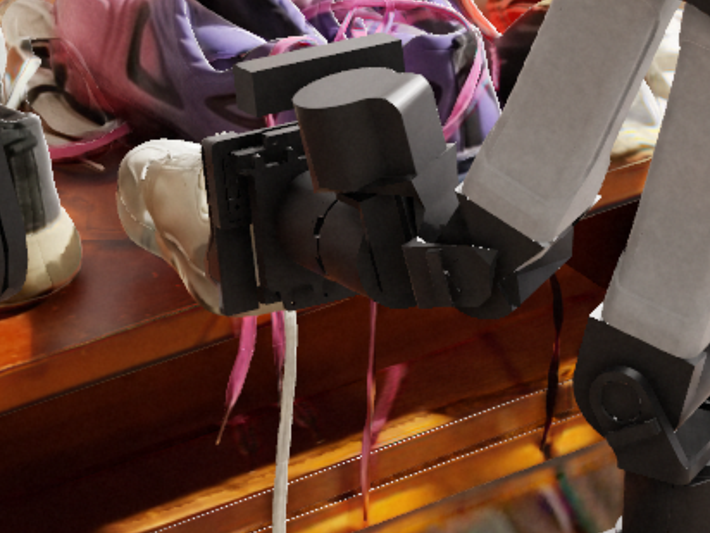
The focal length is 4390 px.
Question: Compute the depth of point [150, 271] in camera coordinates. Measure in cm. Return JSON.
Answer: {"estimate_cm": 261}

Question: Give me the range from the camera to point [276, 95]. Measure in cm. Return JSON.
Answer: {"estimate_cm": 235}

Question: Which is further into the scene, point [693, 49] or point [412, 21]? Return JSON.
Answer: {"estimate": "point [412, 21]"}

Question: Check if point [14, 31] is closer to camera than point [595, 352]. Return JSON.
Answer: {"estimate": false}

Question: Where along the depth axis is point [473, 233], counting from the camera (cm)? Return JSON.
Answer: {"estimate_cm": 227}

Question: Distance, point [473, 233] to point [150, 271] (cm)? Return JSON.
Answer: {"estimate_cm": 39}

